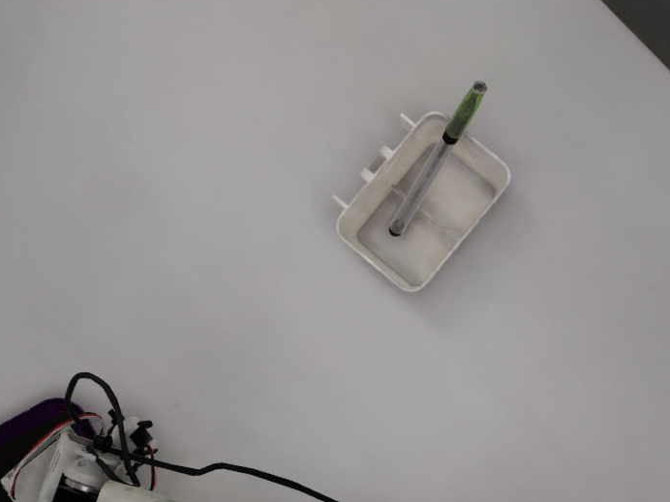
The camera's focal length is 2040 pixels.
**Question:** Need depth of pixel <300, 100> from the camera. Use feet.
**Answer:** 4.0

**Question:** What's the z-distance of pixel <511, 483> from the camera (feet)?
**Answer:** 4.0

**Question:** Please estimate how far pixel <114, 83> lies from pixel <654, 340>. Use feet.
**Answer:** 1.2

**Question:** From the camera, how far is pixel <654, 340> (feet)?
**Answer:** 4.0

